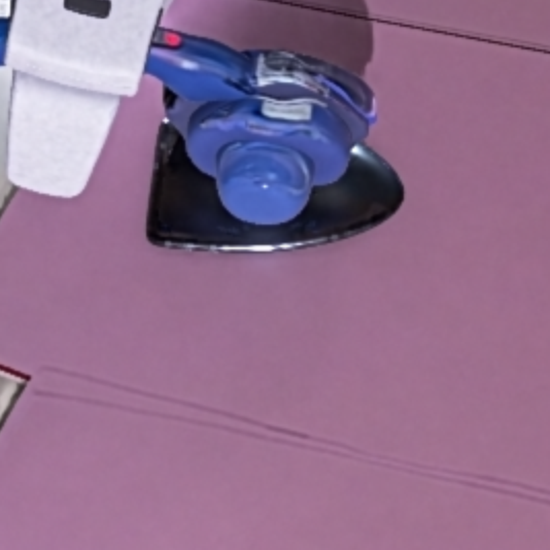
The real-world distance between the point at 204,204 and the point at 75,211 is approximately 0.08 m.
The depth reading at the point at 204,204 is 1.53 m.
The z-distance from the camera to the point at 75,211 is 1.55 m.
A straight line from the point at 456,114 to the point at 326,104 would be 0.14 m long.
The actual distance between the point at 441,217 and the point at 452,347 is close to 0.09 m.
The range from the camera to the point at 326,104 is 1.46 m.
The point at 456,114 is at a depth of 1.57 m.
